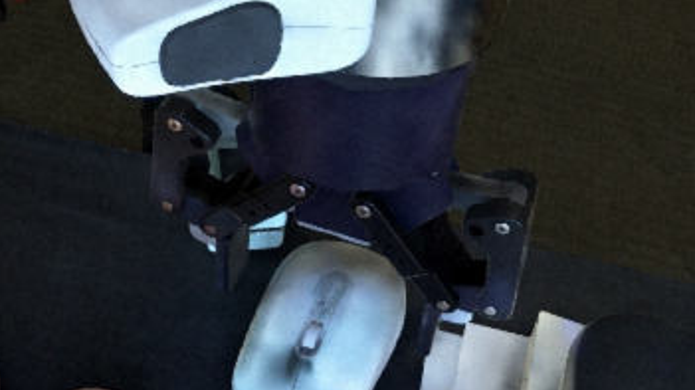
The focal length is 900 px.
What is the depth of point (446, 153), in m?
0.31
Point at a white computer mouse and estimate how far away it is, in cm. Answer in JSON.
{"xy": [337, 335], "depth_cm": 38.2}
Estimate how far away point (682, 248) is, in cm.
153.5
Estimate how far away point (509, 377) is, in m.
0.41
